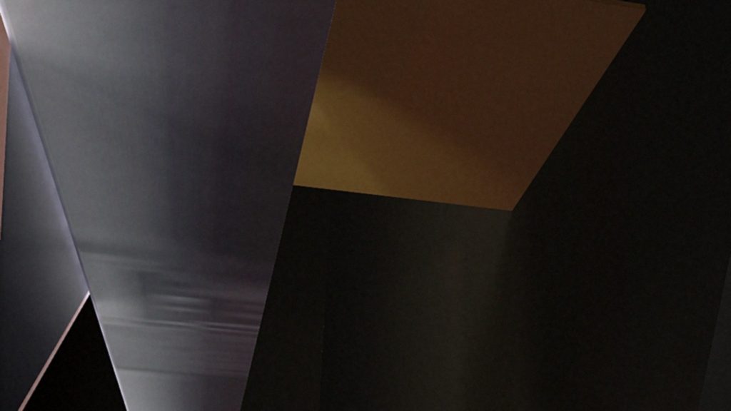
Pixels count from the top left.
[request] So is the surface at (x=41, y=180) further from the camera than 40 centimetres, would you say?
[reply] No
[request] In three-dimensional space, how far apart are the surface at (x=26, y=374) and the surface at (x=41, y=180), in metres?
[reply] 0.037 metres
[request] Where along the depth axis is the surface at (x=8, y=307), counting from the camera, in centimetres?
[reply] 14.6 centimetres
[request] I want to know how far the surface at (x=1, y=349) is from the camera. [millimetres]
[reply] 144 millimetres
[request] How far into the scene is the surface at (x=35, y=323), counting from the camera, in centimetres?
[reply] 16.8 centimetres
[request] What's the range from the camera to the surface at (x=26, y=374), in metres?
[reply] 0.165 metres
